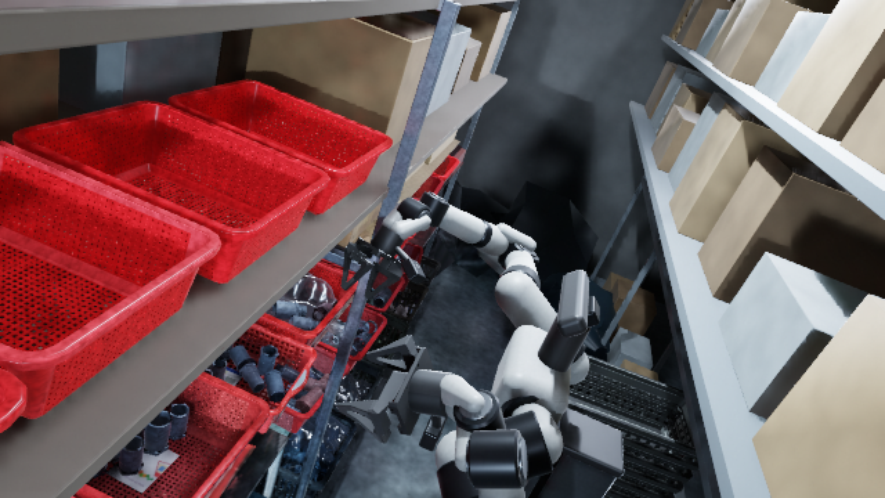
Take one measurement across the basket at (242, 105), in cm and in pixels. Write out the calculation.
Real size ≈ 34.0 cm
Opposite edges: (229, 83), (361, 183)
Size in the image = √((361 - 229)² + (183 - 83)²) = 166 px
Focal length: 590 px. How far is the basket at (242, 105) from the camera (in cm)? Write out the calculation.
Depth = focal length · real size / size in the image = 590 · 34.0 / 166 = 120.8 cm
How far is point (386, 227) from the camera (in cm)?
116.6
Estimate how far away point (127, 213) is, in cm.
71.7
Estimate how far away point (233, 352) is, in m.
1.229
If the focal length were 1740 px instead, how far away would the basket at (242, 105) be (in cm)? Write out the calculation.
Depth = focal length · real size / size in the image = 1740 · 34.0 / 166 = 356.4 cm
